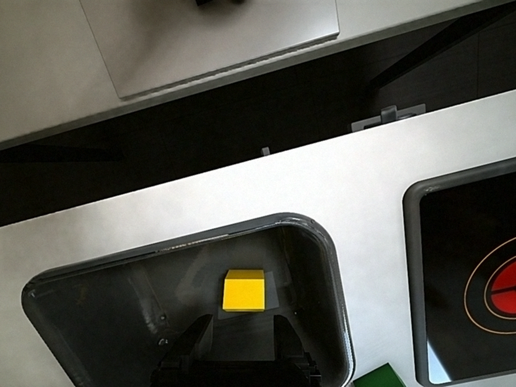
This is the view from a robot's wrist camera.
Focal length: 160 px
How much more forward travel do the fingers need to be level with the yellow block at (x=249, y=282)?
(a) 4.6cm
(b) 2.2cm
(b)

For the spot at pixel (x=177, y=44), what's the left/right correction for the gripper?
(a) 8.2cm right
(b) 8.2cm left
(b)

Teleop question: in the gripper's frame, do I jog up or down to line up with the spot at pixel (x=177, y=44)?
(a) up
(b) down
(a)

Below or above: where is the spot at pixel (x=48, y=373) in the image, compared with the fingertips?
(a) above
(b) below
(b)

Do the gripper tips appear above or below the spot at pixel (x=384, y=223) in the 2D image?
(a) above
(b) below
(b)

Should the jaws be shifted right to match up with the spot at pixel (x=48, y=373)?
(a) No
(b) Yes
(a)

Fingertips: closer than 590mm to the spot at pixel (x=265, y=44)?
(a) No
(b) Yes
(b)

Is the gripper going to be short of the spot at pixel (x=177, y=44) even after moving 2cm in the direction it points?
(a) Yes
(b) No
(b)

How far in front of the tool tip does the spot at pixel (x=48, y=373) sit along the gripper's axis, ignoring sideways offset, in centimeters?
1.1cm

